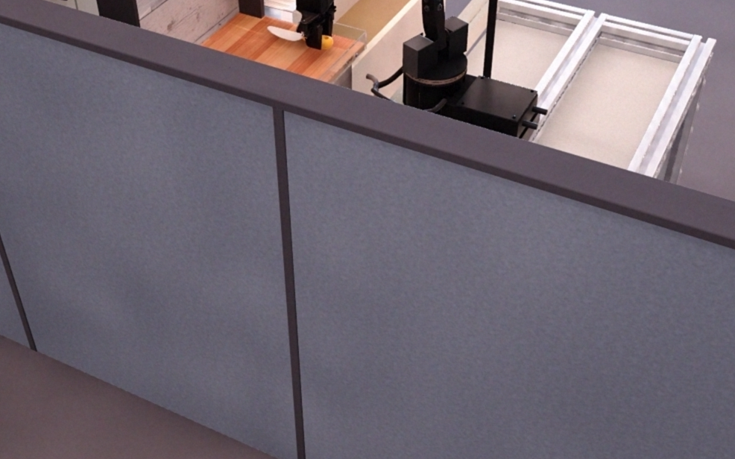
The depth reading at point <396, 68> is 2.01 m.
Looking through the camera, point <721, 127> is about 2.45 m away.
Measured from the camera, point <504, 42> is 1.83 m away.
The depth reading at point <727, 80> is 2.60 m.
